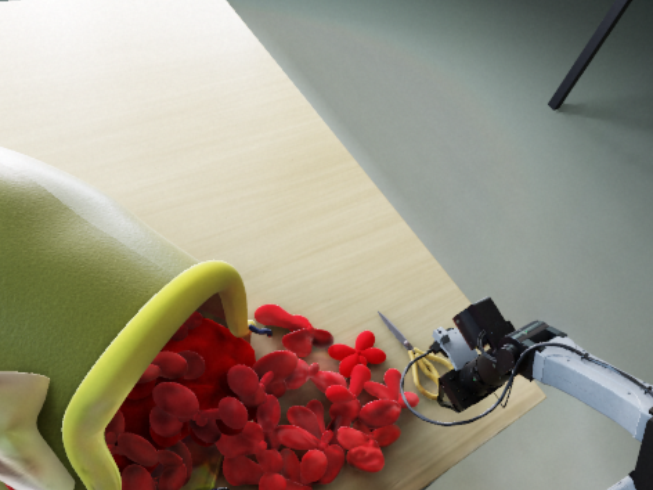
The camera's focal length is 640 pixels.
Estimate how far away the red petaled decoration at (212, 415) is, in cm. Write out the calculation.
Actual size ≈ 13.3 cm
Edge pixels: (153, 407), (247, 420)
Size in the image = √((247 − 153)² + (420 − 407)²) = 95 px
Distance = focal length × actual size ÷ size in the image = 640 × 13.3 ÷ 95 = 89.6 cm
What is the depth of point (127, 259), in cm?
86.2
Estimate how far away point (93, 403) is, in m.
0.761
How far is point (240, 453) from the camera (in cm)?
98.1
